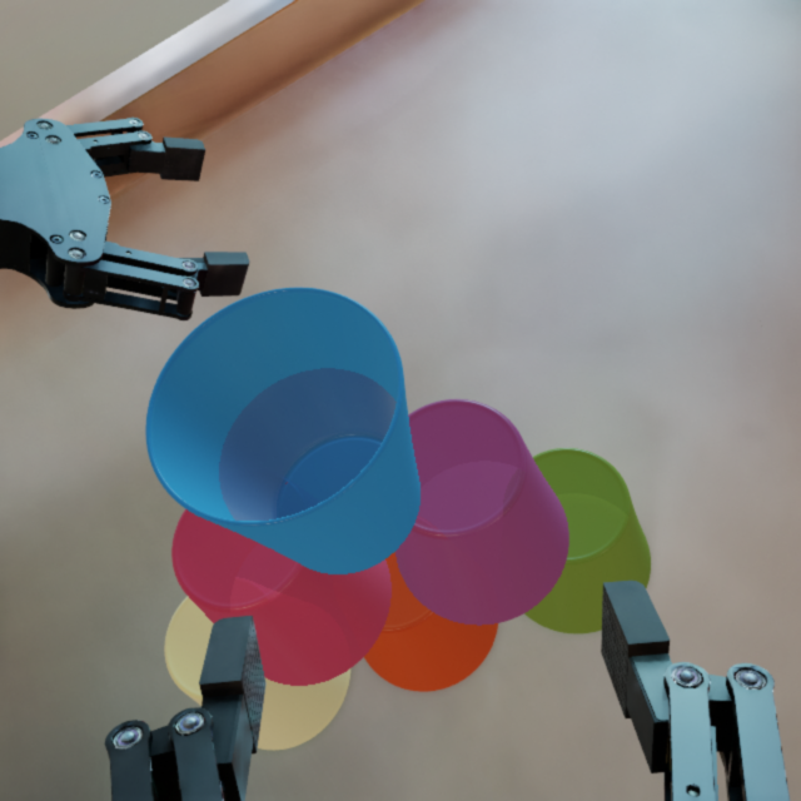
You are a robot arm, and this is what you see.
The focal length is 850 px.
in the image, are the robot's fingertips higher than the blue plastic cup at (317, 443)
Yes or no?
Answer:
No.
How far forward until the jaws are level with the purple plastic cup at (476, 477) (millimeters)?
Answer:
Still 131 millimeters.
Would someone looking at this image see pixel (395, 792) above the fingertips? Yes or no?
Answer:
No.
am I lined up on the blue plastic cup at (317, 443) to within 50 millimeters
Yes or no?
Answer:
yes
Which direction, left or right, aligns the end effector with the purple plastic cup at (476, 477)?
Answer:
Right, I think.
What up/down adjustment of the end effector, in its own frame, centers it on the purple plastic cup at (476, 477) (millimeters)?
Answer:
You'd move 39 millimeters down.
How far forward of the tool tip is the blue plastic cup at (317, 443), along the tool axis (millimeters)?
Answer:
About 114 millimeters.
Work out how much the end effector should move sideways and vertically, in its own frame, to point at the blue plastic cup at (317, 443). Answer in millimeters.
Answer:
Move 29 millimeters left and 15 millimeters down.
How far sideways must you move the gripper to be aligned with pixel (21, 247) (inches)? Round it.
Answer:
About 6 inches left, I think.
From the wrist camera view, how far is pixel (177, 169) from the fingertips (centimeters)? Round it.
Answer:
Around 30 centimeters to pixel (177, 169).
